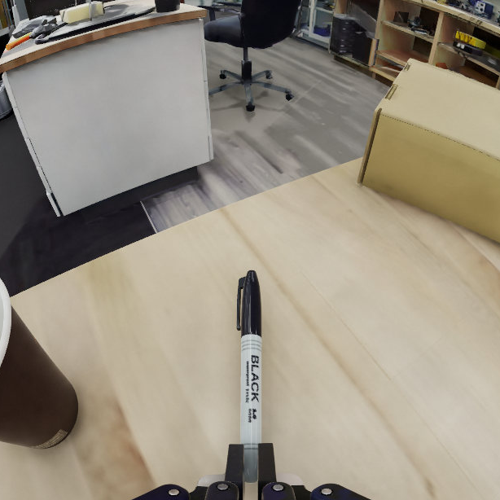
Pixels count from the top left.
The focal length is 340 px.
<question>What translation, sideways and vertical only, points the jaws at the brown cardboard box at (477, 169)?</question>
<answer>right by 20.9 centimeters and up by 19.0 centimeters</answer>
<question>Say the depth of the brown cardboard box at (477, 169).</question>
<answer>26.3 centimeters</answer>
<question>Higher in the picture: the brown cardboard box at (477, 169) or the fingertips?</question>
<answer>the brown cardboard box at (477, 169)</answer>
